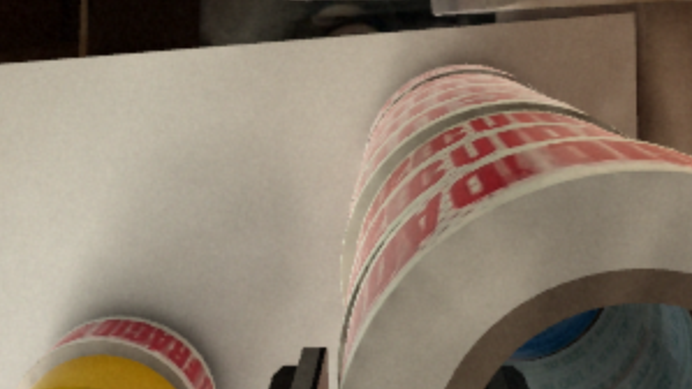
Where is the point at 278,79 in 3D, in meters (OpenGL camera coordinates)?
(-0.047, 0.084, -0.479)

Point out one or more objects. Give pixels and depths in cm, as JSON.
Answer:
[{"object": "red-lettered tape roll", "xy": [135, 339], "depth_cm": 50.4}]

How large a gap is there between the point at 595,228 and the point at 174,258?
1.373ft

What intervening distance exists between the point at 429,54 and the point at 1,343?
396 millimetres

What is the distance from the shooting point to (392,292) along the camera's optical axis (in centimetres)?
15.2

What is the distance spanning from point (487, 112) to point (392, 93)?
21.5cm

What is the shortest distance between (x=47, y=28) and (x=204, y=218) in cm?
83.0

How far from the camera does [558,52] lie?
0.460m

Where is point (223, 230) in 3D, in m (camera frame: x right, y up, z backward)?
(-0.090, -0.025, -0.511)

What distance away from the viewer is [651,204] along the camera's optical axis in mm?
143

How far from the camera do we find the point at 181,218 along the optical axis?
20.13 inches

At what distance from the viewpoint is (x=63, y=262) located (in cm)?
52.7

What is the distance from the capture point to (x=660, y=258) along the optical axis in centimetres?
14.6

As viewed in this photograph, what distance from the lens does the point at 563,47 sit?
18.05 inches

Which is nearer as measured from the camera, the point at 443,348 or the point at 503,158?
the point at 443,348

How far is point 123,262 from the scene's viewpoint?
1.717 ft

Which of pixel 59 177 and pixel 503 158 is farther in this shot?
pixel 59 177
